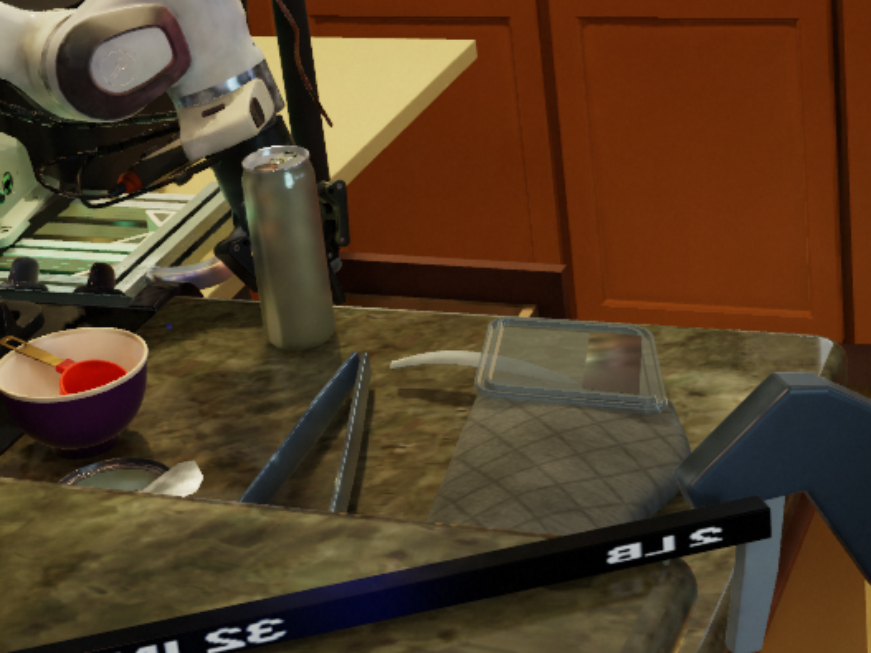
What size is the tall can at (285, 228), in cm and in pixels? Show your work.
True span ≈ 16.0 cm
Edge pixels: (273, 147), (303, 348)
Apparent span = √((303 − 273)² + (348 − 147)²) = 203 px
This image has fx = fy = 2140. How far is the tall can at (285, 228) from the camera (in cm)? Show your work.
Distance from the camera = focal length × true span ÷ apparent span = 2140 × 16.0 ÷ 203 = 168.7 cm
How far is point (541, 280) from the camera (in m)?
1.93
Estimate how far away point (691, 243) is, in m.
3.36
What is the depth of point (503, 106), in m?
3.38
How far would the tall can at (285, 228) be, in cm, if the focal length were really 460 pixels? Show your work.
Distance from the camera = focal length × true span ÷ apparent span = 460 × 16.0 ÷ 203 = 36.3 cm
